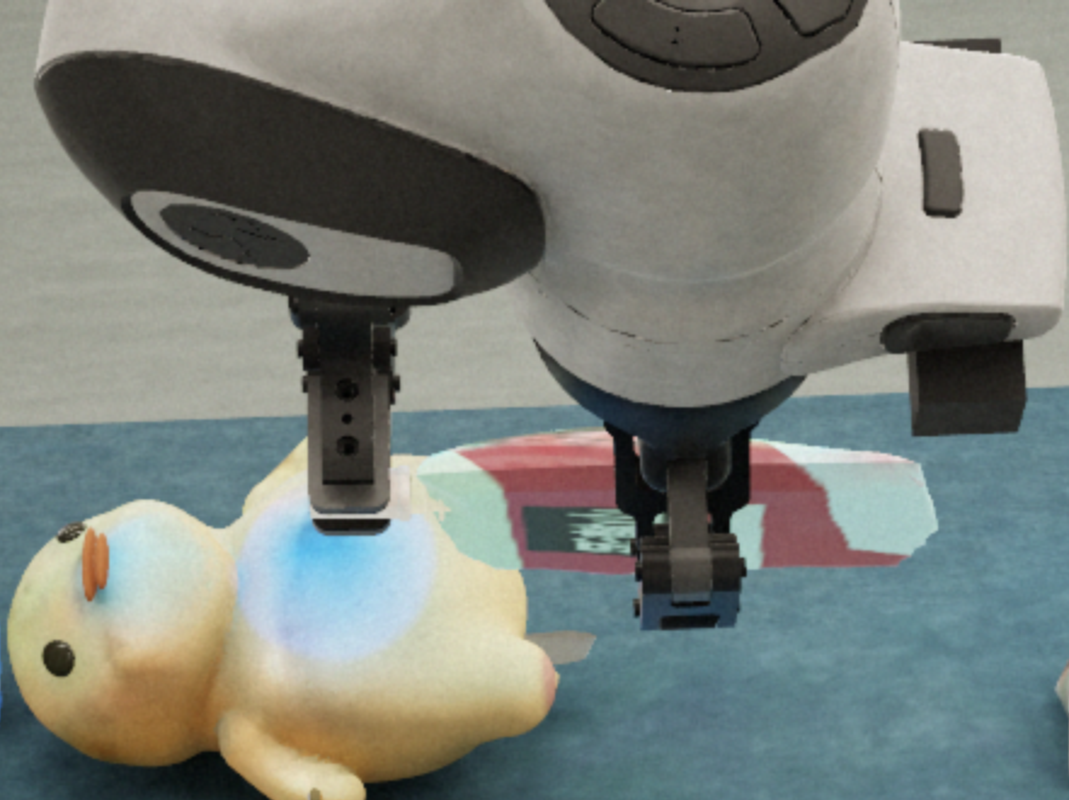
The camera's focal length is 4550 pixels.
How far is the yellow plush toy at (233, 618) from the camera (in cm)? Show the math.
True span ≈ 16.8 cm
Endpoints: (72, 522), (465, 756)
Span in the image = sqrt((465 - 72)^2 + (756 - 522)^2) = 457 px
Depth = focal length * true span / span in the image = 4550 * 16.8 / 457 = 167.3 cm
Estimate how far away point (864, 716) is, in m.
1.746
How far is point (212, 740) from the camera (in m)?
1.689
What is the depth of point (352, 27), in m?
0.909
